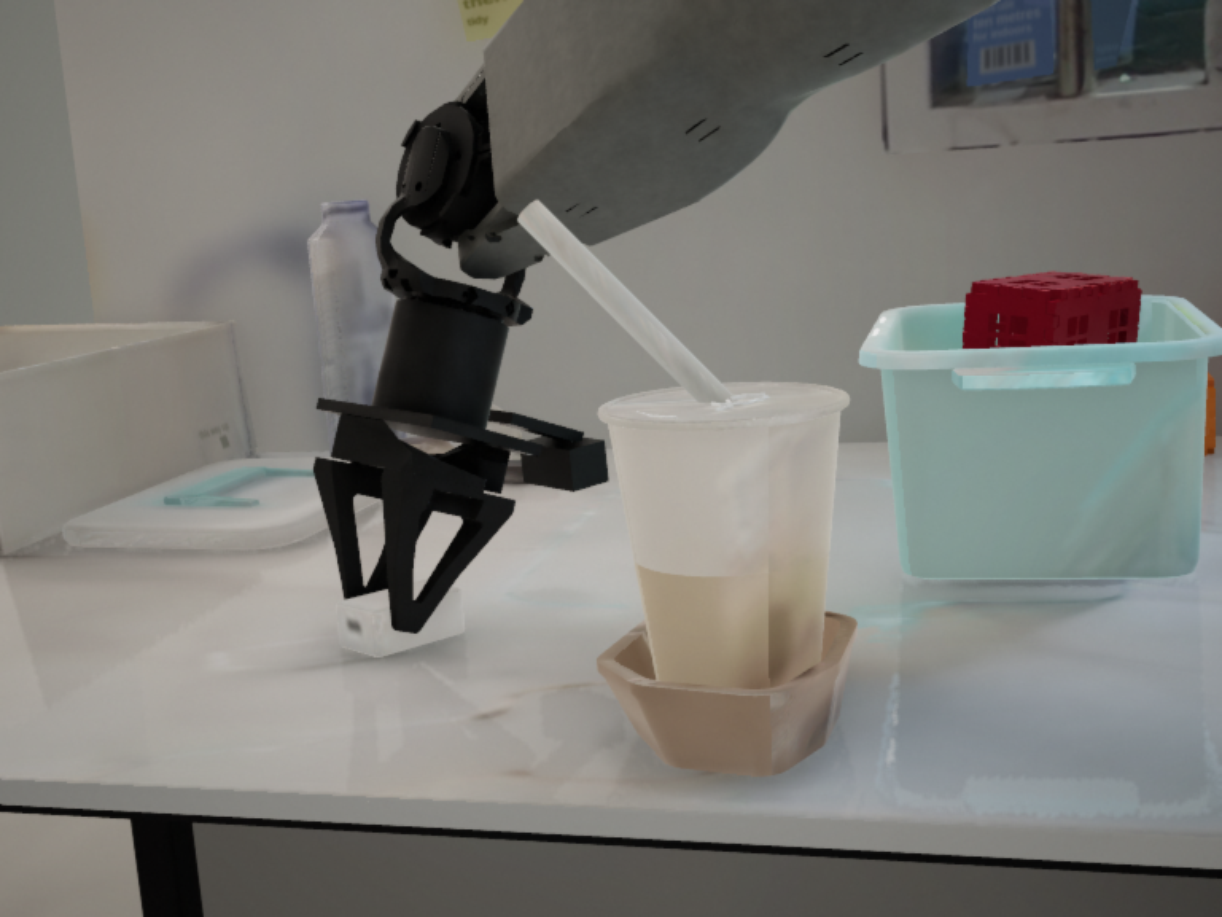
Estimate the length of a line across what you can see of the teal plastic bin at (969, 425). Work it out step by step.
Physical span ~ 15.2 cm
Edges: (887, 437), (1204, 437)
Span in pixels = 1204 - 887 = 317 px
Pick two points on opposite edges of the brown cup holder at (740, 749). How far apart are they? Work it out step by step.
Physical span ~ 8.6 cm
Edges: (619, 703), (843, 691)
Span in pixels = sqrt((843 - 619)**2 + (703 - 691)**2) = 224 px
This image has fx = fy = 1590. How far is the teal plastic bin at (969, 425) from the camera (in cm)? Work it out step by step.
Depth = focal length * physical span / span in pixels = 1590 * 15.2 / 317 = 76.2 cm
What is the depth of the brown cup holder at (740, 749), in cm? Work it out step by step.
Depth = focal length * physical span / span in pixels = 1590 * 8.6 / 224 = 61.0 cm
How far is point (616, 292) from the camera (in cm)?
61.3
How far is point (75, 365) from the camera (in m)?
1.123
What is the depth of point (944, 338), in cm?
99.5
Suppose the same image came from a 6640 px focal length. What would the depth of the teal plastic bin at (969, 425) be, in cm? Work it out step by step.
Depth = focal length * physical span / span in pixels = 6640 * 15.2 / 317 = 318.4 cm
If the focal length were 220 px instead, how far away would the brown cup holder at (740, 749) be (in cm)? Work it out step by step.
Depth = focal length * physical span / span in pixels = 220 * 8.6 / 224 = 8.4 cm
